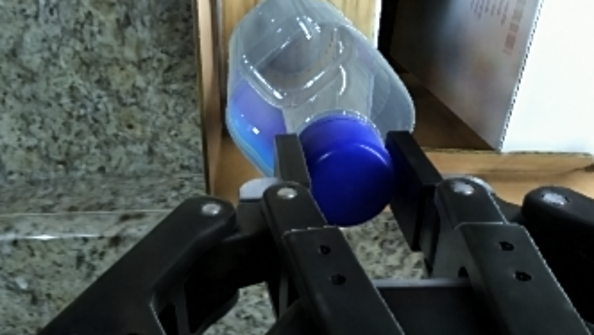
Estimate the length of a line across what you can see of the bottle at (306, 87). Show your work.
Real span ≈ 6.1 cm
Edges: (234, 142), (368, 41)
Span in the image = √((368 - 234)² + (142 - 41)²) = 168 px
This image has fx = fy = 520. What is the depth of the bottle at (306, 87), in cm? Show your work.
Depth = focal length · real span / span in the image = 520 · 6.1 / 168 = 18.9 cm
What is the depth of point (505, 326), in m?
0.079
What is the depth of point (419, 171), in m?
0.138
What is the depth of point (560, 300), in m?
0.082
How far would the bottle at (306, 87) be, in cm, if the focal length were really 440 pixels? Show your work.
Depth = focal length · real span / span in the image = 440 · 6.1 / 168 = 16.0 cm
